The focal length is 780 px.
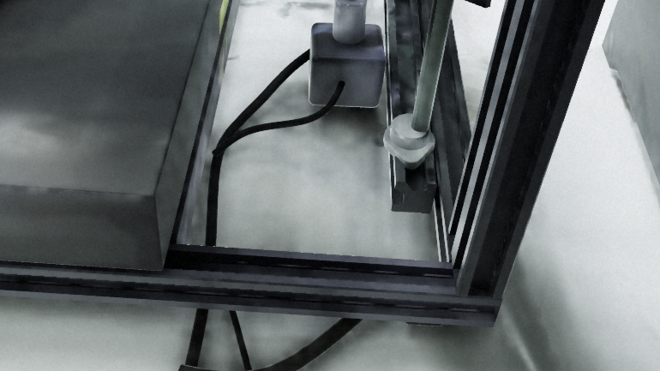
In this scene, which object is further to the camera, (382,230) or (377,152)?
(377,152)

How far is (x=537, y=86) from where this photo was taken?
0.262 m

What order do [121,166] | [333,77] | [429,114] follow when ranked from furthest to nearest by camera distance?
[333,77] → [429,114] → [121,166]

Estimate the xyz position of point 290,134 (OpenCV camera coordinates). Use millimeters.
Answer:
(-23, -29, 455)

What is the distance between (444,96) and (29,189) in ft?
0.780

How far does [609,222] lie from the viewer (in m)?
0.418

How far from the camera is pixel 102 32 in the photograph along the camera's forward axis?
0.379 m

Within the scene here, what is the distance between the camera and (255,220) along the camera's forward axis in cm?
39.9

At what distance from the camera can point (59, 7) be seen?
39.3cm

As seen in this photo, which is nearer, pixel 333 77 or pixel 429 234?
pixel 429 234

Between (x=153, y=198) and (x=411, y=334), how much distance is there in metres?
0.133

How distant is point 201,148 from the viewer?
40.1 centimetres

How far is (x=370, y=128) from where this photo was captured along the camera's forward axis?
18.31 inches

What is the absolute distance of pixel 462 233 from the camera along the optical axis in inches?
12.69

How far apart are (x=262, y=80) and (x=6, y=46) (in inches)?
6.66

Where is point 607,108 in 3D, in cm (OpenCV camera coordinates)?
(17.8, -4.9, 49.9)

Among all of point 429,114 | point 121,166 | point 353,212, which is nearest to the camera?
point 121,166

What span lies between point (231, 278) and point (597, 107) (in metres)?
0.289

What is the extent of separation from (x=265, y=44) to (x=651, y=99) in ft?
0.809

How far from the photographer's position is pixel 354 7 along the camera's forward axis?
0.434 metres

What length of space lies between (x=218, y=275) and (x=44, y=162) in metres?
0.082

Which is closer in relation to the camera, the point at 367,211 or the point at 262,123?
the point at 367,211

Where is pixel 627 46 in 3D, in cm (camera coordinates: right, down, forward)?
(19.2, -9.0, 50.3)
